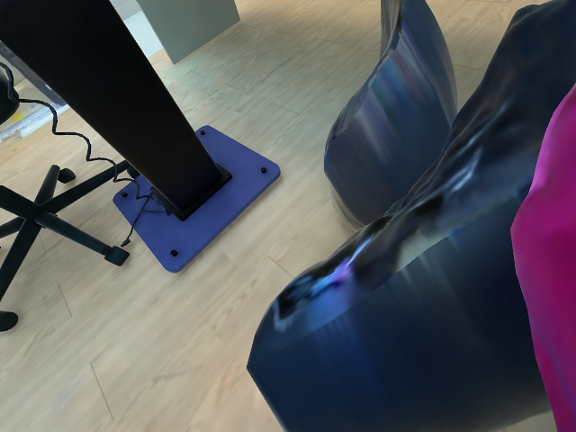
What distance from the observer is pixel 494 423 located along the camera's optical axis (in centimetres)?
13.0

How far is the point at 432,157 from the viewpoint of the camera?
1.117ft

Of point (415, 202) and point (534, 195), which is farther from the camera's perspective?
point (415, 202)

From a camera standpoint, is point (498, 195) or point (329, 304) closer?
point (498, 195)

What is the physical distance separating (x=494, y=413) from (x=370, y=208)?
1.012 ft

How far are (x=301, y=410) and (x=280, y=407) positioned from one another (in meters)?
0.013

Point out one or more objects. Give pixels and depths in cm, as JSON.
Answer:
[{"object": "office chair", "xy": [31, 220], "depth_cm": 72.6}]

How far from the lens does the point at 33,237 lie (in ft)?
2.385

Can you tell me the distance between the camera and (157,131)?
0.555m

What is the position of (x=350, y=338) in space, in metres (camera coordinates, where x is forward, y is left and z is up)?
(0.131, -0.033, -0.064)

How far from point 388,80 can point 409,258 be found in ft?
0.870

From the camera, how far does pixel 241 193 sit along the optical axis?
2.365 ft

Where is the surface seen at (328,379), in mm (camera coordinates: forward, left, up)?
(137, -22, -89)

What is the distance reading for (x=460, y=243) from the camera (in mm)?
107

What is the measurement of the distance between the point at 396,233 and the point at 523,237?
0.082 m

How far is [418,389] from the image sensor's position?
126 mm

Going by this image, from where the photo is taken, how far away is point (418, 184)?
16.5 centimetres

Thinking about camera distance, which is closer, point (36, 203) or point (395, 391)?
point (395, 391)
